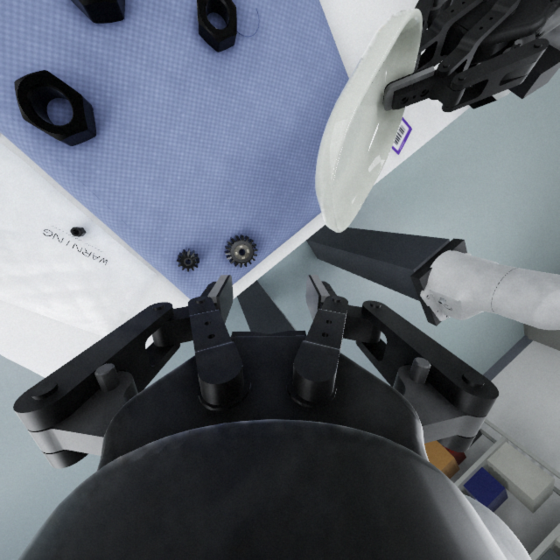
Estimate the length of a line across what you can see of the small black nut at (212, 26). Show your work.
Real span ≈ 4.6 cm
Edges: (197, 26), (237, 26)
Span in pixels = 237 − 197 = 40 px
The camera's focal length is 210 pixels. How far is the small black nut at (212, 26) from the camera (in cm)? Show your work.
Depth = focal length × real span ÷ span in pixels = 210 × 4.6 ÷ 40 = 24.1 cm
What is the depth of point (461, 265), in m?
0.522
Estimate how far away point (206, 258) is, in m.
0.343
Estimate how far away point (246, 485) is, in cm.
2.1
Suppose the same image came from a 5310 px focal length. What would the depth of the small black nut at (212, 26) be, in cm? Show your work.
Depth = focal length × real span ÷ span in pixels = 5310 × 4.6 ÷ 40 = 610.6 cm
